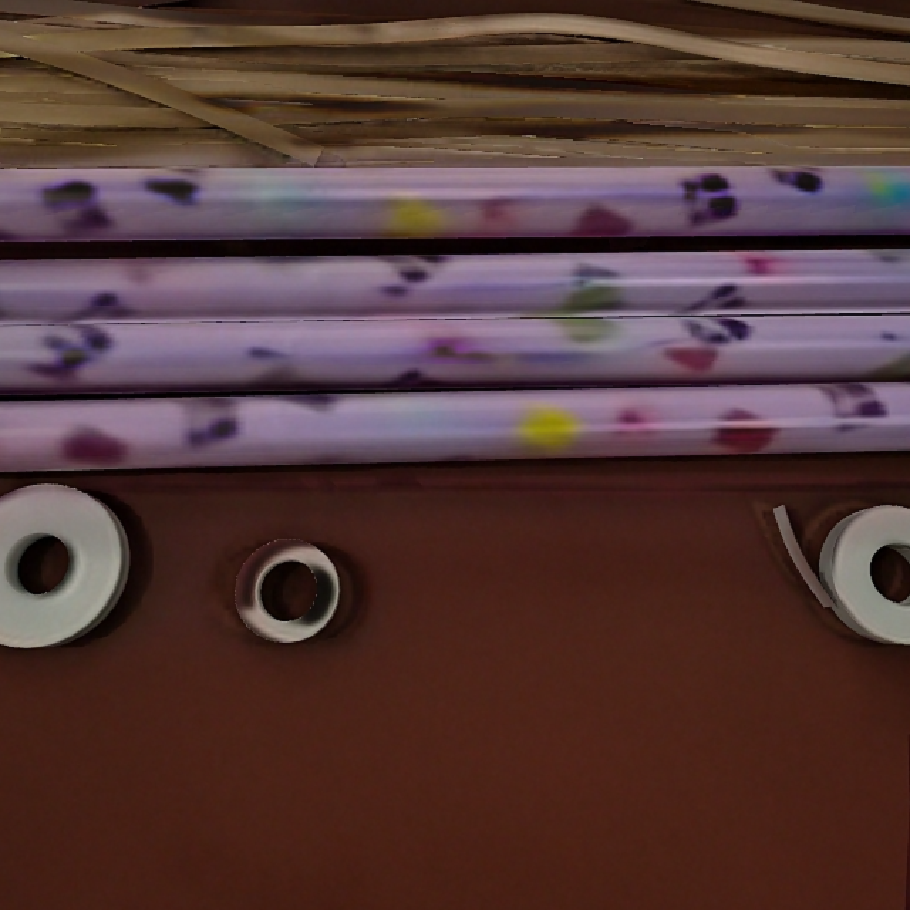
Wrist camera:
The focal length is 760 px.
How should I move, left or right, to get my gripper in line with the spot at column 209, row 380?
left
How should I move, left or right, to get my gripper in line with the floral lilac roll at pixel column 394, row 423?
left
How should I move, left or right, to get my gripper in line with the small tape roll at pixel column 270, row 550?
left
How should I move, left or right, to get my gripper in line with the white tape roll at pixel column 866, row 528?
right
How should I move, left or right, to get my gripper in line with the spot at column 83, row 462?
left
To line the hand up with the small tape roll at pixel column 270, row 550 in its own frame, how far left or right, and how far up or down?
2.8 inches to the left and 0.8 inches down
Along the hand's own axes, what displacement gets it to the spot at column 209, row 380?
3.8 inches to the left, 1.9 inches up and 9.7 inches forward
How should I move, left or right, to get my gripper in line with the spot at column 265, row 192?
left
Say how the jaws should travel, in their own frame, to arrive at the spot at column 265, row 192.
3.0 inches to the left, 5.0 inches up and 10.2 inches forward
